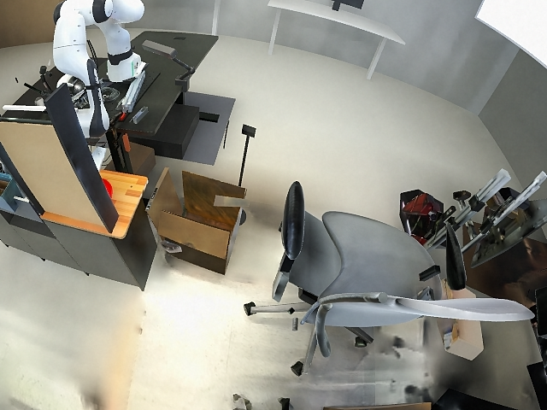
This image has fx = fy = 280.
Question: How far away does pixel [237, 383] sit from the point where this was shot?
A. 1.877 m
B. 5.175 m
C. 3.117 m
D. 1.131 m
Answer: D

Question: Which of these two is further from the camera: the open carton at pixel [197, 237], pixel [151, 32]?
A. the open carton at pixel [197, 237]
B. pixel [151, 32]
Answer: B

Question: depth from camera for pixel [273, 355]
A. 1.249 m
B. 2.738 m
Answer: A

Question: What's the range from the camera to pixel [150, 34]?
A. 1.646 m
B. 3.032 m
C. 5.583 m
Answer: A

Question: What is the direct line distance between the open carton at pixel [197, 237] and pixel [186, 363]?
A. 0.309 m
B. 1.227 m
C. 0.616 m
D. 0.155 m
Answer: C

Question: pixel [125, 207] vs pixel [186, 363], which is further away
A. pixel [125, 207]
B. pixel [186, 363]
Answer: B

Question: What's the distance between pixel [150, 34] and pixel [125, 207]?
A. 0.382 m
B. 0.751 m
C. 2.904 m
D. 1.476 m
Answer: D

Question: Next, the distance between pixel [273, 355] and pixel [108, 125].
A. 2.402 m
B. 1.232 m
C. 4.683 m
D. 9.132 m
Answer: B

